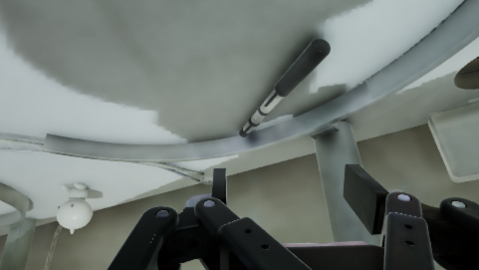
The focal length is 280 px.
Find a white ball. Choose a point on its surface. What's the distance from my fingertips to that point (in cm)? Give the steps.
Where the fingertips would meet: pixel (283, 177), depth ≈ 17.2 cm
White ball: pixel (72, 210), depth ≈ 40.6 cm
Ahead = object depth - fingertip depth = 40.6 - 17.2 = 23.4 cm
Right of the fingertips ≈ -26.0 cm
Down from the fingertips ≈ 8.7 cm
Distance = sqrt(ahead^2 + right^2 + down^2) = sqrt(23.4^2 + (-26.0)^2 + 8.7^2) = 36.0 cm
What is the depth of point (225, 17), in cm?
17.2
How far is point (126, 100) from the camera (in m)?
0.24
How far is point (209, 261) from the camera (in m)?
0.12
